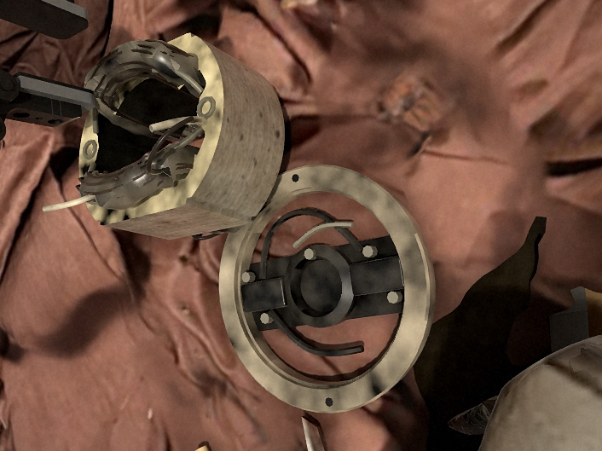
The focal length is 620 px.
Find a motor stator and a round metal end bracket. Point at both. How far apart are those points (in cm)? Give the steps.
Motor stator: at (216, 194), depth ≈ 25.3 cm
Round metal end bracket: at (350, 273), depth ≈ 27.4 cm
Offset in the image plane ≈ 6.6 cm
Depth offset = 27.4 − 25.3 = 2.1 cm
Total distance = √(offset in the image plane² + depth offset²) = √(6.6² + 2.1²) = 6.9 cm
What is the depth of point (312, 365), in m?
0.294
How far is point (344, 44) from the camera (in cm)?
28.7
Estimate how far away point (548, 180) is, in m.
0.239
